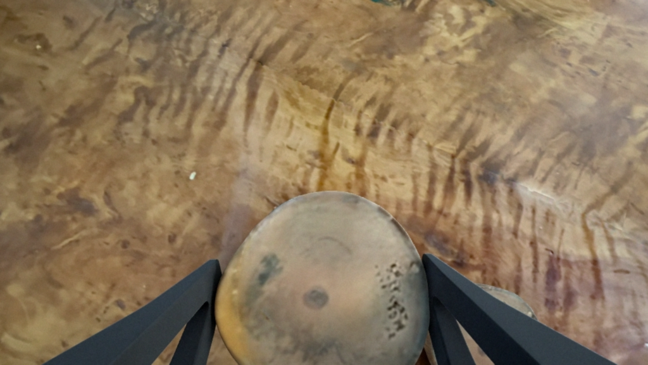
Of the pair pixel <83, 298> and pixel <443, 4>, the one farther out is pixel <443, 4>.
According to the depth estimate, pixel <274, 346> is ten centimetres from the camera.
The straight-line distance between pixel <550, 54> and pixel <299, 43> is twenty-one centimetres.
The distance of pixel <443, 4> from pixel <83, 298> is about thirty-six centimetres.
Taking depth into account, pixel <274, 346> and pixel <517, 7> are thirty-two centimetres apart.
